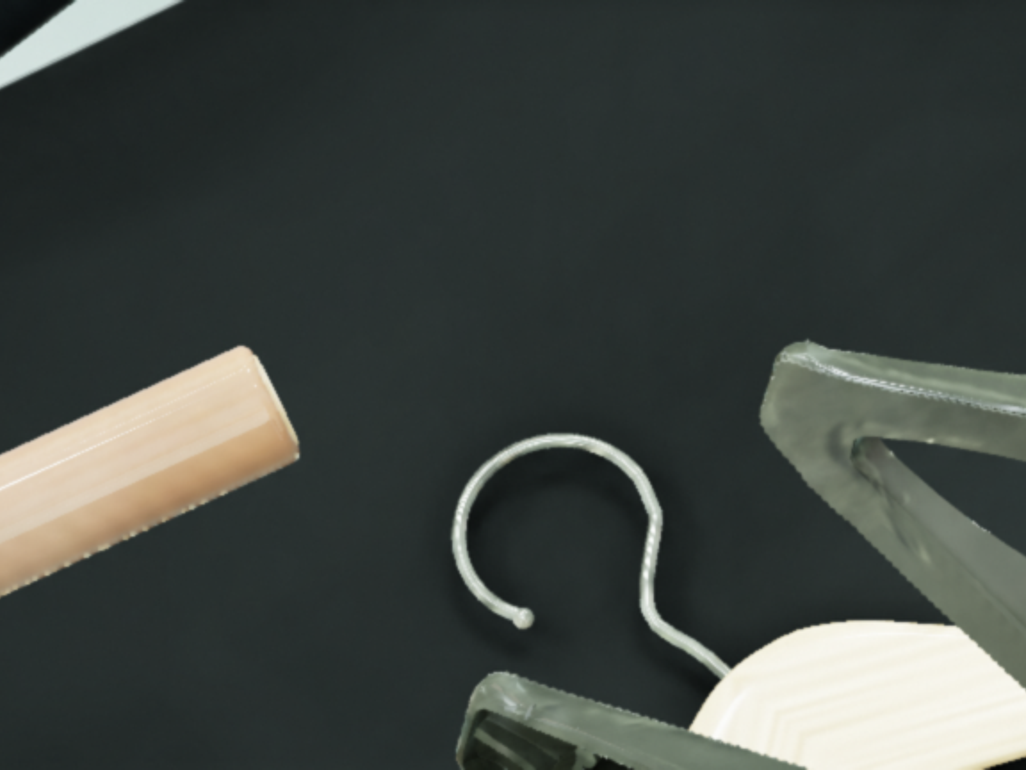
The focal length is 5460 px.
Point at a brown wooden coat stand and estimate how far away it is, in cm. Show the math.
Pixel: (155, 476)
Opposite edges: (79, 419), (133, 536)
Size in pixels = √((133 − 79)² + (536 − 419)²) = 129 px
Real size ≈ 1.7 cm
Distance = focal length × real size ÷ size in pixels = 5460 × 1.7 ÷ 129 = 72.0 cm
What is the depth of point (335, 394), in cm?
131.5
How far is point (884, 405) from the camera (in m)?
0.702
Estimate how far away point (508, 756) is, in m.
0.655
